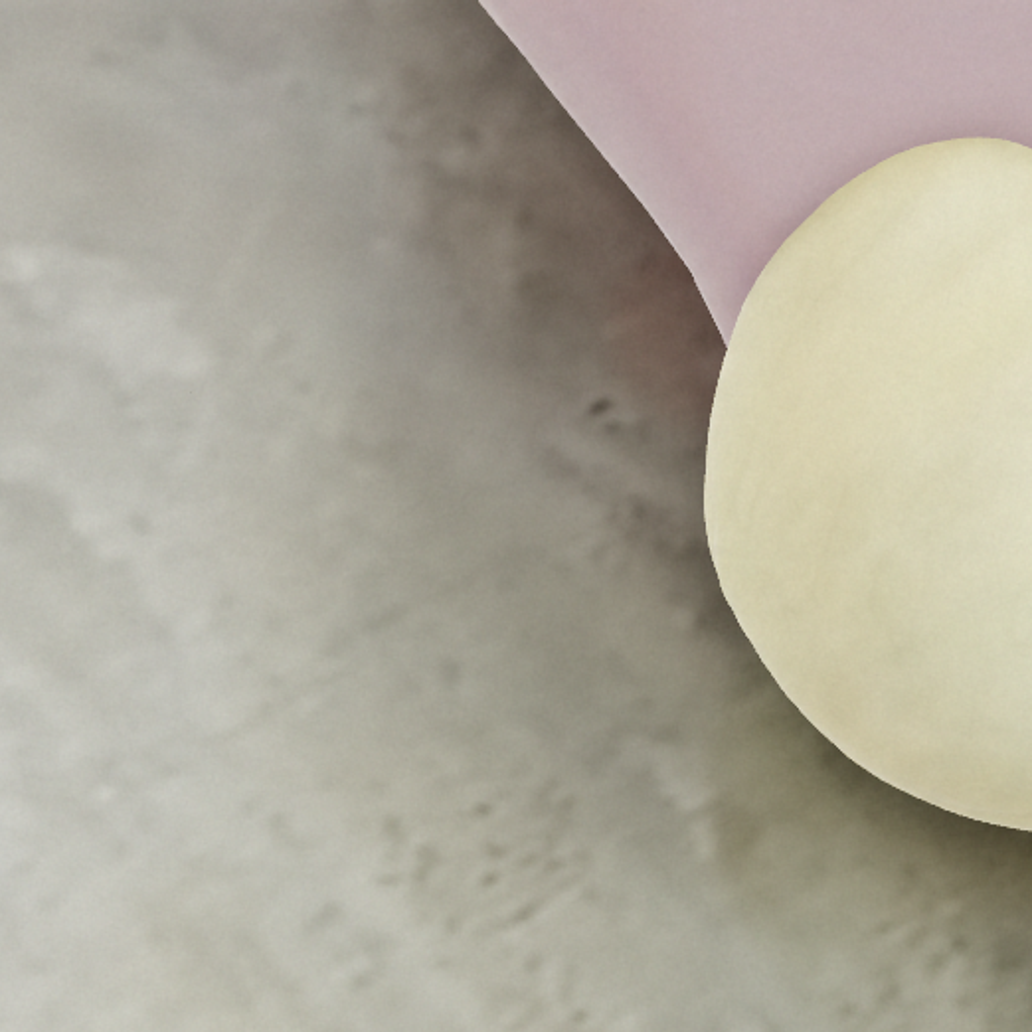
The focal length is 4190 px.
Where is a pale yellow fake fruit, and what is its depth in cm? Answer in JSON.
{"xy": [965, 487], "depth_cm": 30.2}
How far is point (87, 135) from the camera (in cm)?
37.9
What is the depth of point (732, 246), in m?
0.325
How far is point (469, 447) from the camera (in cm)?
36.4
